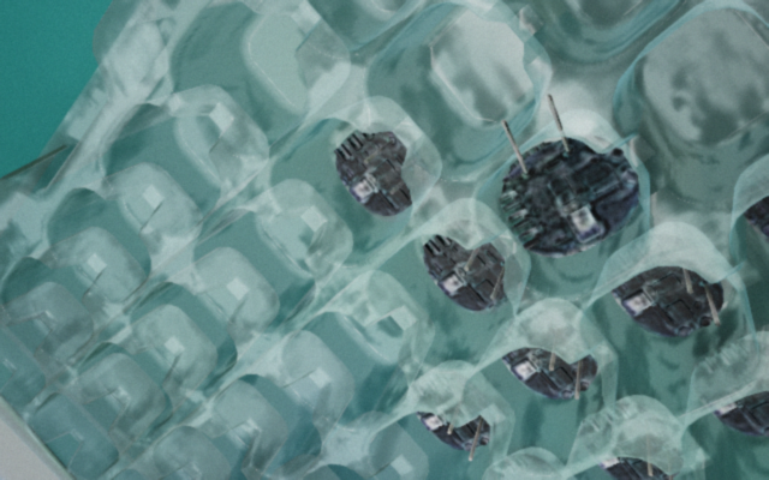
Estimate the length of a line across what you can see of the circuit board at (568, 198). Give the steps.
Real span ≈ 2.4 cm
Edge pixels: (503, 183), (634, 214)
Span in pixels = √((634 − 503)² + (214 − 183)²) = 135 px
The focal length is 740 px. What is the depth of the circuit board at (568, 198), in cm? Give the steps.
Distance = focal length × real span ÷ span in pixels = 740 × 2.4 ÷ 135 = 13.2 cm
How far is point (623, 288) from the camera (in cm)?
16.2
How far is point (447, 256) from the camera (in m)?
0.18
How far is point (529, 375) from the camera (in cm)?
17.9
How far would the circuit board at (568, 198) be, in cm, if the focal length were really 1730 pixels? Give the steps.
Distance = focal length × real span ÷ span in pixels = 1730 × 2.4 ÷ 135 = 30.8 cm
